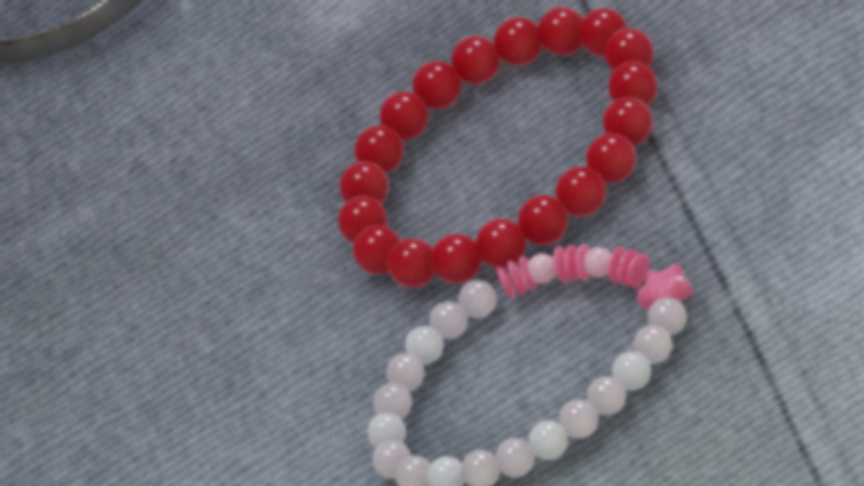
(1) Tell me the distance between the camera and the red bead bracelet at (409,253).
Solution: about 98.5cm
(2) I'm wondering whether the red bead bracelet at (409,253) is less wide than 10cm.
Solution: yes
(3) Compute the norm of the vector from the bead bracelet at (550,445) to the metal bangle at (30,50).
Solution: about 17.9cm
